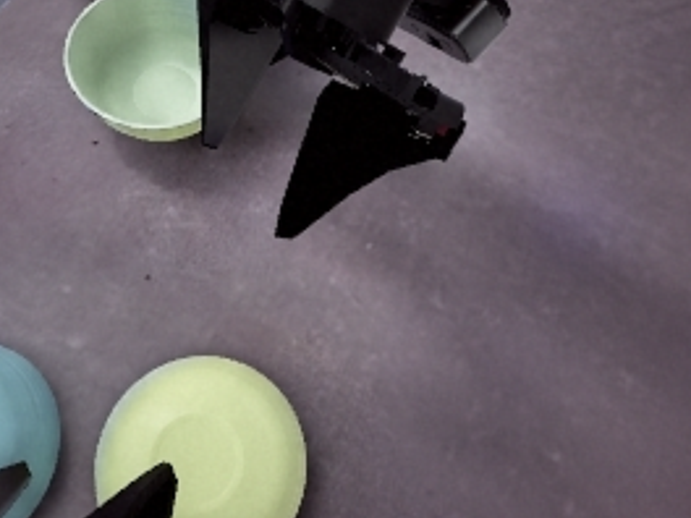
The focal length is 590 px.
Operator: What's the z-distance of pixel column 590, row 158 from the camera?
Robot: About 51.1 cm
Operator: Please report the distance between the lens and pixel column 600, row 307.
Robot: About 46.6 cm
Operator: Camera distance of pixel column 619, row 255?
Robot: About 48.4 cm
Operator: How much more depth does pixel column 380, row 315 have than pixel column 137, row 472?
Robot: About 11.4 cm
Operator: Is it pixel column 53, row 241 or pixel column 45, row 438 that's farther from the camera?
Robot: Pixel column 53, row 241
